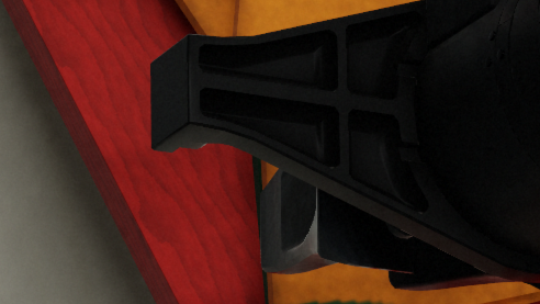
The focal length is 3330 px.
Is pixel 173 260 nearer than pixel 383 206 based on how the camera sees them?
No

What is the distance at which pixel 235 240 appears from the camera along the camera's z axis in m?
0.86

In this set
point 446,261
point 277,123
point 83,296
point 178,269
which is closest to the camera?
point 277,123

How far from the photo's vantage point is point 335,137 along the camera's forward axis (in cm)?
70.2

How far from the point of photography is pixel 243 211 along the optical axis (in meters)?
0.87

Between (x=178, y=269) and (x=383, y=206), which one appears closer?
(x=383, y=206)

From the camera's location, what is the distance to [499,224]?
2.308 ft

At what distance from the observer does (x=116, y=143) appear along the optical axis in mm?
880

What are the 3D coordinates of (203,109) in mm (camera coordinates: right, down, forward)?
(-14, -9, 693)

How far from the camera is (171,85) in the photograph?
0.69 meters

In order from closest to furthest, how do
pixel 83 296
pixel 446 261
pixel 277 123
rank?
pixel 277 123 → pixel 446 261 → pixel 83 296

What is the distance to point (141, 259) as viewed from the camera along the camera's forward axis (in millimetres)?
874

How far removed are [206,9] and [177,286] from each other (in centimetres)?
8.5

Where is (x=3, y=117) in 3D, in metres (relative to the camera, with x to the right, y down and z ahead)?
(-0.079, -0.010, 0.984)

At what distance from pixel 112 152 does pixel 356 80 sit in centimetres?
17.8

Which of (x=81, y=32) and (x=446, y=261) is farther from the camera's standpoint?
(x=81, y=32)

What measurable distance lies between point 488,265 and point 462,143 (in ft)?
0.10

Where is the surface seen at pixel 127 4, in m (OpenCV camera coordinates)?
(-0.039, -0.040, 0.909)

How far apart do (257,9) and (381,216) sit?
19.5 cm

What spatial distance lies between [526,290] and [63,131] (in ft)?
0.62

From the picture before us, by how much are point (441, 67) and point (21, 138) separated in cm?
29.7

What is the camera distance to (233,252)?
860 millimetres

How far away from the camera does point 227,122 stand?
2.261 ft
